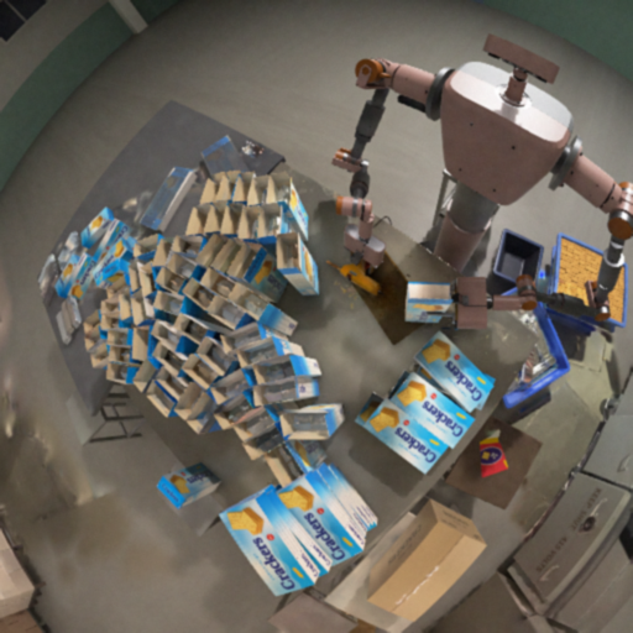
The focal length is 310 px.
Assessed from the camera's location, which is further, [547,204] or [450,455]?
[547,204]

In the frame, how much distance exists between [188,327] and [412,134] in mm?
2180

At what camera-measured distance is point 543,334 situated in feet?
4.889

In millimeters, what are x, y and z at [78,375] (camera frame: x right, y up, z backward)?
(-1280, -316, -1337)

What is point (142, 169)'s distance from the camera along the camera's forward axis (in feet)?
5.051

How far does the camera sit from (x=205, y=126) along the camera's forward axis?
149.3 cm

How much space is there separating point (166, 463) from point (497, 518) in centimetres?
229.4

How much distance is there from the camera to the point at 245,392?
823 mm

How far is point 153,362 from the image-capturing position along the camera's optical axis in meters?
0.902

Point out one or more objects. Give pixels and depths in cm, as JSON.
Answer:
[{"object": "cracker box", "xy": [284, 512], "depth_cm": 65.0}, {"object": "brown square slab", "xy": [466, 479], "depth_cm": 105.8}]

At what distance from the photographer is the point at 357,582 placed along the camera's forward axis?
104.2 cm

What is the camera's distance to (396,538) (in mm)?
1063

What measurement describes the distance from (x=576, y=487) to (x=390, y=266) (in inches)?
65.88

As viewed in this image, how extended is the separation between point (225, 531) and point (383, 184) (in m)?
2.671

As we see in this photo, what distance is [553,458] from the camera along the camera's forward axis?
143.0cm

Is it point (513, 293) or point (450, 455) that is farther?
point (513, 293)

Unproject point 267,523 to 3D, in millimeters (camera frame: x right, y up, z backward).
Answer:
(-104, -442, -567)

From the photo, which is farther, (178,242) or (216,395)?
(178,242)
